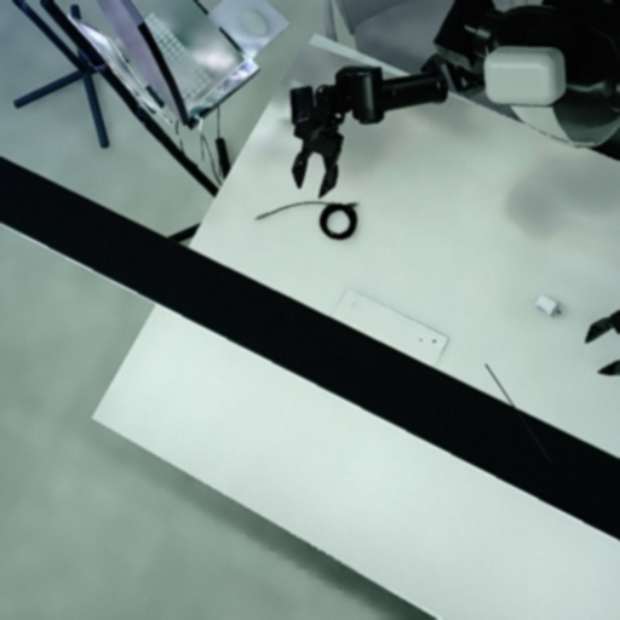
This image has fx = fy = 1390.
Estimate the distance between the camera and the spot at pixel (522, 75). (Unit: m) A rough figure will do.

2.7 metres

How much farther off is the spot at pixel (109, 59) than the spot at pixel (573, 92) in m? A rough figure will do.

0.6 metres

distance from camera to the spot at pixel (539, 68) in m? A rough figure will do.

2.7 metres

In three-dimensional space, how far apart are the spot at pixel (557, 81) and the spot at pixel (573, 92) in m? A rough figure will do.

0.1 metres

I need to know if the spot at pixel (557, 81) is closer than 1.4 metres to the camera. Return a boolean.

False

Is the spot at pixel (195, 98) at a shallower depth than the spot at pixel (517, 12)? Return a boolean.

False

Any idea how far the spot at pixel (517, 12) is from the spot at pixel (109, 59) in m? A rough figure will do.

1.1 metres

